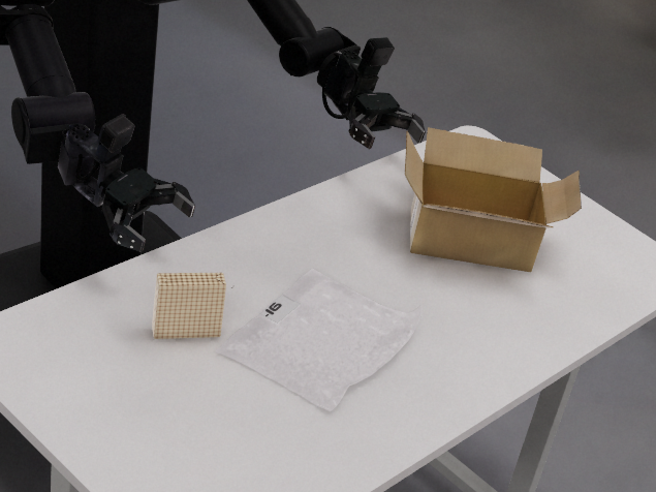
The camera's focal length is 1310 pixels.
Operator: Where along the depth axis is the beige plaid box at (x=193, y=297), counting from the camera? Report lengths in centimeters.
Robot: about 195 centimeters
Operator: Give me the width of the beige plaid box at (x=193, y=297), please. Report lengths in centimeters.
Robot: about 10 centimeters
Operator: Depth check: which is nearer the camera, the brown cardboard box at (x=498, y=186) or the clear bubble wrap at (x=323, y=348)?
Robot: the clear bubble wrap
